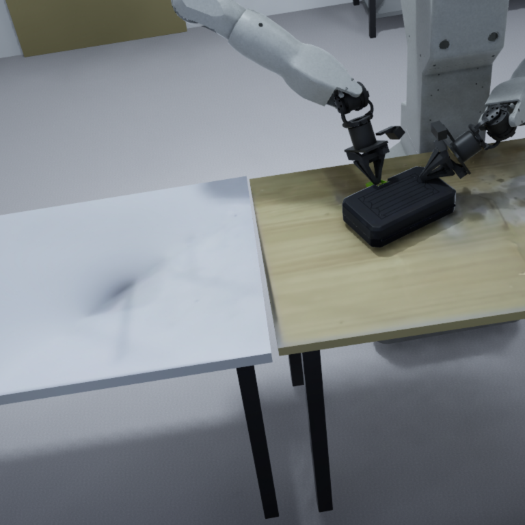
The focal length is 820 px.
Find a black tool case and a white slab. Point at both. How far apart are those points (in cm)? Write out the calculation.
Black tool case: at (372, 218), depth ≈ 190.1 cm
White slab: at (112, 266), depth ≈ 196.1 cm
Difference across the image ≈ 62.3 cm
Depth difference = 196.1 - 190.1 = 6.0 cm
Distance = √(difference across the image² + depth difference²) = √(62.3² + 6.0²) = 62.6 cm
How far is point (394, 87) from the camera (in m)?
3.81
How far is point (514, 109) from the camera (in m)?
1.91
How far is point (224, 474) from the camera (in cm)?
238.8
